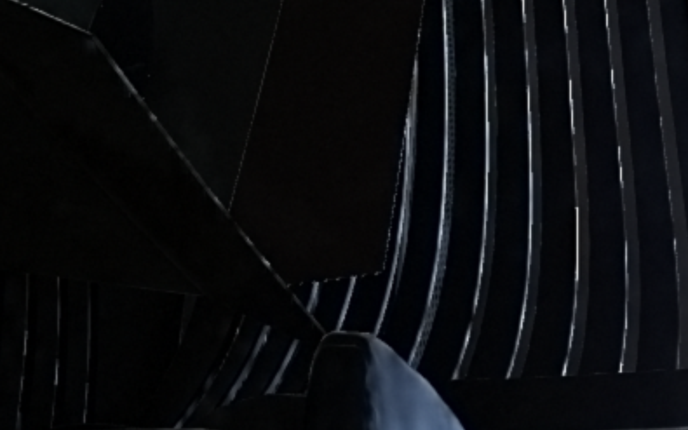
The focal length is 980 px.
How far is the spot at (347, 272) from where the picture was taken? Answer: 45 centimeters
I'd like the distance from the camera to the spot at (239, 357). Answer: 56 centimeters
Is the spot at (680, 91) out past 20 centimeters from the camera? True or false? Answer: true
